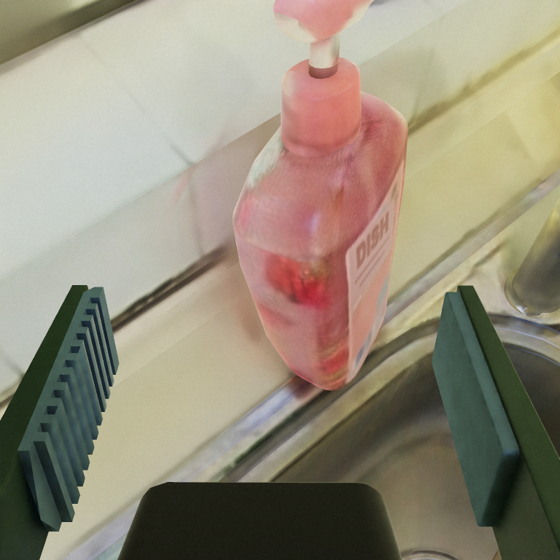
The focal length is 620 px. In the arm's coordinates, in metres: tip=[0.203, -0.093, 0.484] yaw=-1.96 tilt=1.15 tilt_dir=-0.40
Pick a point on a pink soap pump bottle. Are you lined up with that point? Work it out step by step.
Pink soap pump bottle: pixel (300, 292)
Where the gripper would land if it went straight down: (267, 544)
Gap right in the image ~ 0.015 m
Gap up in the image ~ 0.082 m
Image right, in the arm's axes = (cos(yaw), sin(yaw)) = (cos(-1.96), sin(-1.96)) = (-0.379, -0.925)
Image up, in the arm's axes = (-sin(yaw), cos(yaw)) = (0.925, -0.379)
Move = gap right * image right + gap up * image up = 0.015 * (-0.379, -0.925) + 0.082 * (0.925, -0.379) = (0.070, -0.045) m
Goal = tip + move = (0.203, -0.093) + (0.070, -0.045) = (0.273, -0.138) m
Length of the move = sqrt(0.070**2 + (-0.045)**2) = 0.083 m
Lined up (within 0.02 m)? 0.083 >= 0.02, so no
